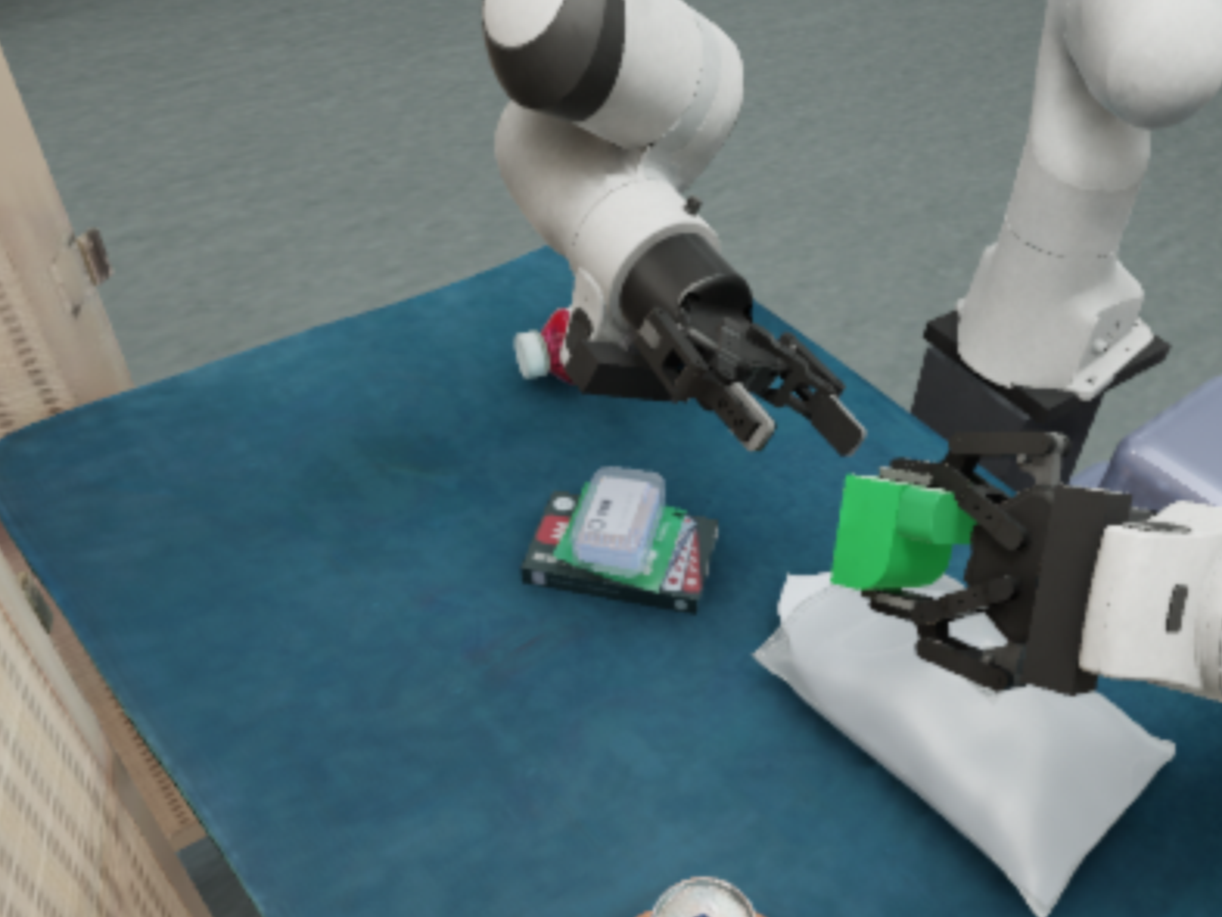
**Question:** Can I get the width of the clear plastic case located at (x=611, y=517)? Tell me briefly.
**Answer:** Approximately 6.4 cm.

